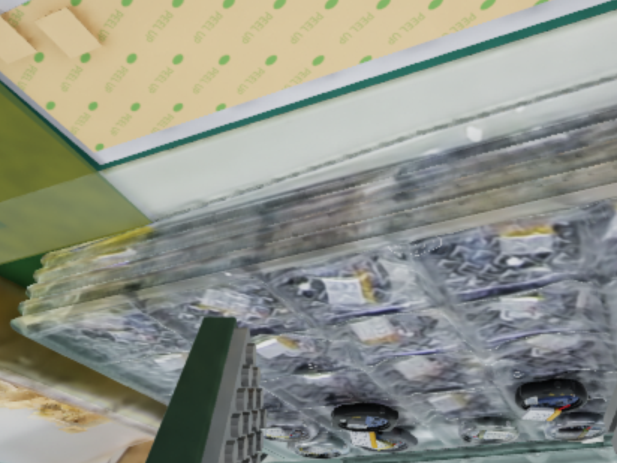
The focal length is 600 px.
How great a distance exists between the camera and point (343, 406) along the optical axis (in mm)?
413

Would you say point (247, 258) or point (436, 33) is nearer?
point (436, 33)

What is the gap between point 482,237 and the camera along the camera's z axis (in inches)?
9.57

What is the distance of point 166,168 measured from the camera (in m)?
0.28

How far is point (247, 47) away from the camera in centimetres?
22.1

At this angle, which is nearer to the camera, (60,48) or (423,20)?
(423,20)

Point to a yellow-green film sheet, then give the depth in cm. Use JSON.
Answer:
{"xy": [26, 174], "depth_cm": 29.5}

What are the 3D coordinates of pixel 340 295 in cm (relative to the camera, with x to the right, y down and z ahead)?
(1.6, 3.1, 28.8)

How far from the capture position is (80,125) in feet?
0.86

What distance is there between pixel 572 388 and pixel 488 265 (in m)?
0.14

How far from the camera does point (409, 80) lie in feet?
0.75

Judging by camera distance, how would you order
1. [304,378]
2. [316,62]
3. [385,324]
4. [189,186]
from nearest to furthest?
[316,62] < [189,186] < [385,324] < [304,378]

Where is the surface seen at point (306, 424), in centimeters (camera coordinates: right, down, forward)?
(-0.1, 14.1, 44.0)

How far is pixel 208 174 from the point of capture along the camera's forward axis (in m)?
0.28

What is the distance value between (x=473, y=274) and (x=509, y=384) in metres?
0.14

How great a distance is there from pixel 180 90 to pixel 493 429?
1.049ft

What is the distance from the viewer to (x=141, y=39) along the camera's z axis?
22.4 cm

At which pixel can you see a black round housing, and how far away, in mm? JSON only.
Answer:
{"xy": [562, 388], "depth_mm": 348}

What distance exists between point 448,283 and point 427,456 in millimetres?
444
